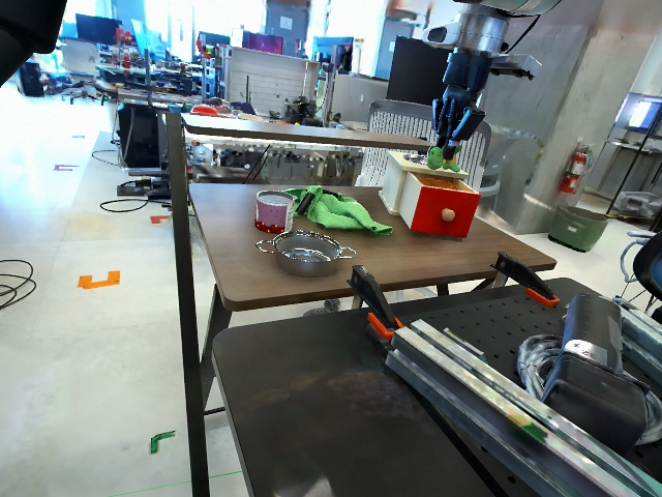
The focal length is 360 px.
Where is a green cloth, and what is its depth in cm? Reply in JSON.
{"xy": [317, 208], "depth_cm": 69.2}
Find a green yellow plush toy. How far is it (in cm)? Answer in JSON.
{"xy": [432, 158], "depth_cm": 68.7}
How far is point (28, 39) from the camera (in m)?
0.137
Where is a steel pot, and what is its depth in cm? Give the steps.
Position in the image: (295, 245)
Edge pixels: (276, 254), (356, 254)
Span in the image = 356 − 276 = 80 px
True span ≈ 11.7 cm
Depth = focal length × true span / span in the image = 360 × 11.7 / 80 = 52.6 cm
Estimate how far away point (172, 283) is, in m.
1.653
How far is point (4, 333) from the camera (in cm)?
123.5
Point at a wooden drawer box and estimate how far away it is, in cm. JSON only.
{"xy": [443, 208], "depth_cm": 68.2}
